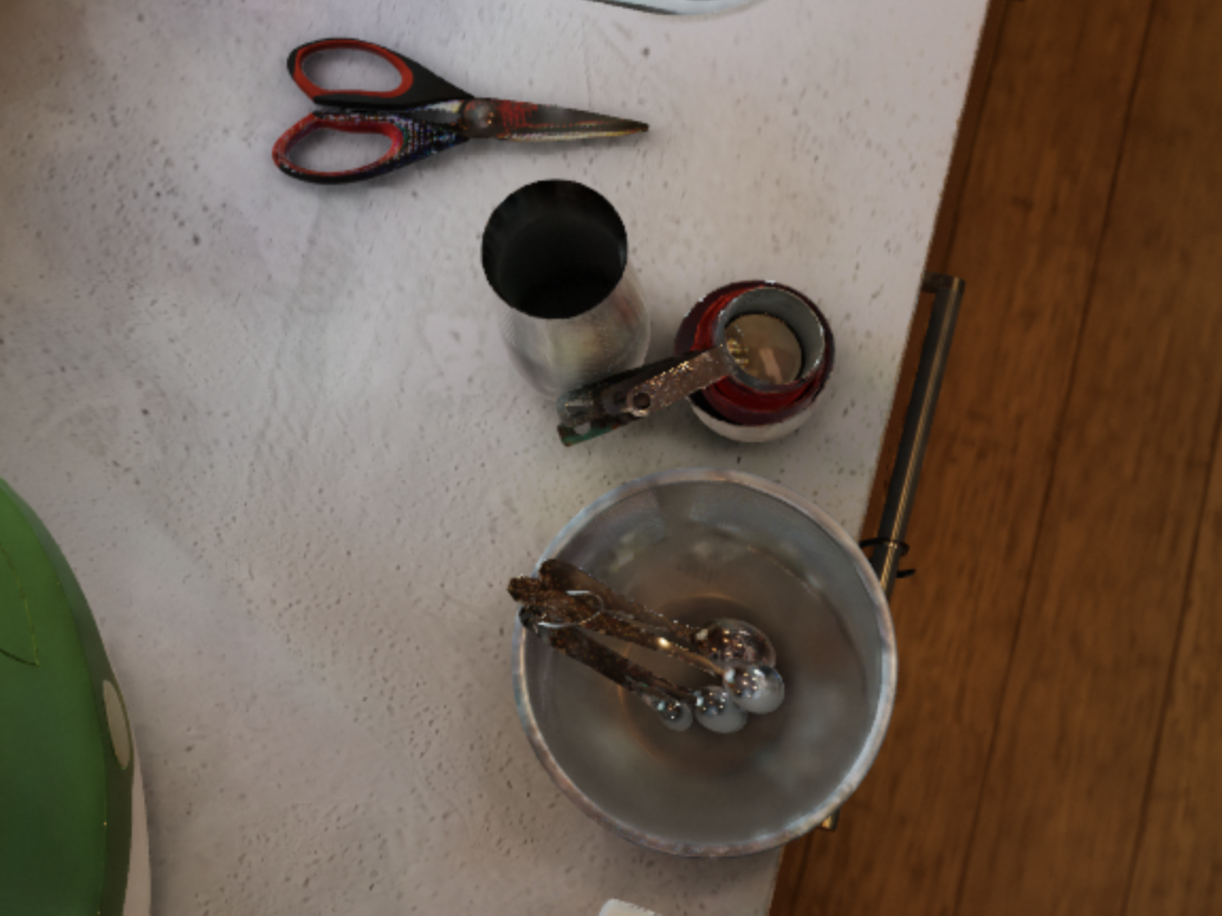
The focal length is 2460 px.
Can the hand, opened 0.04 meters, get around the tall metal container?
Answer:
no
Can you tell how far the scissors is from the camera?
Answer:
Relative to the camera, the scissors sits at a depth of 1.44 meters.
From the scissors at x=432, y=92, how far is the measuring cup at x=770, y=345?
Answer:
The distance separating the scissors at x=432, y=92 and the measuring cup at x=770, y=345 is roughly 0.25 meters.
